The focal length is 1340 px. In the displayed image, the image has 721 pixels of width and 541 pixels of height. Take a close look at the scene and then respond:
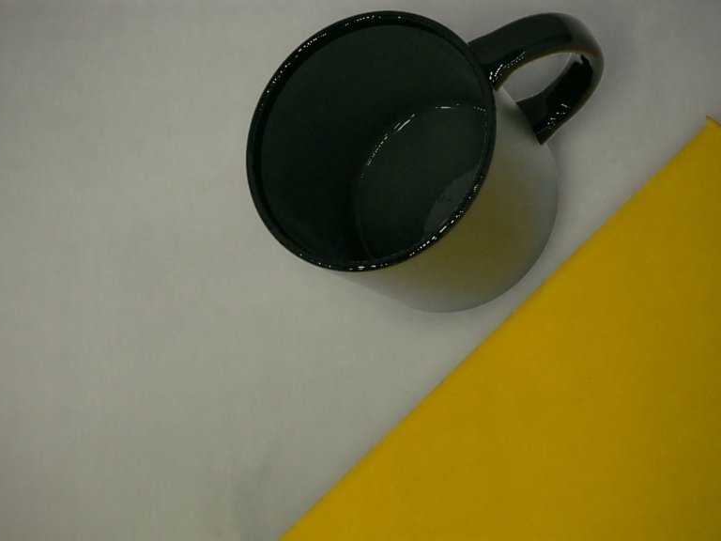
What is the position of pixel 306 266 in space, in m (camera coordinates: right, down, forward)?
(-0.022, -0.002, 0.544)

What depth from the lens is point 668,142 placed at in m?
0.49

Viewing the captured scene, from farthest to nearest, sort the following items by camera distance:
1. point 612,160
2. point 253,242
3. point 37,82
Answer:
point 37,82
point 253,242
point 612,160

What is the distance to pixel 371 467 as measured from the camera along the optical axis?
50.9cm

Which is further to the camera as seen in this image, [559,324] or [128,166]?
[128,166]

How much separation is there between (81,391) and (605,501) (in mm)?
233

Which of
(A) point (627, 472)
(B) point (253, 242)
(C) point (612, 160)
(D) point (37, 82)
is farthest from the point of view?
(D) point (37, 82)

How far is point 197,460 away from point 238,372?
39mm

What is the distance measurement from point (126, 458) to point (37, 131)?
6.40 inches

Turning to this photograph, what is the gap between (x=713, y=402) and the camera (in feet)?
1.51

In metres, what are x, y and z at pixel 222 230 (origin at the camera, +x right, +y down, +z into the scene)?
(-0.058, -0.017, 0.564)

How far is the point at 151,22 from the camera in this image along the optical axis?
605 millimetres

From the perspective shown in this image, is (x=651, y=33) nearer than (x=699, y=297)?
No

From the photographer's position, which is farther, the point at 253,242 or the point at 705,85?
the point at 253,242

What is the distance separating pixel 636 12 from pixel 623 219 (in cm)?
8.2

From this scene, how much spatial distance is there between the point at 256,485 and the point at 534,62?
0.20 metres

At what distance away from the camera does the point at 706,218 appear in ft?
1.56

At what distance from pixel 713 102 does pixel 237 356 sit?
0.693 feet

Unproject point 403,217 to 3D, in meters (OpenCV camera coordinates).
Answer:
(0.017, -0.021, 0.522)

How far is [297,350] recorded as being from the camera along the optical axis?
537 mm

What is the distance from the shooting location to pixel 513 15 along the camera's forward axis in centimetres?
53.1

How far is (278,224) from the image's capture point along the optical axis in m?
0.46

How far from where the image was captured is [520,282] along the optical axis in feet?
1.65
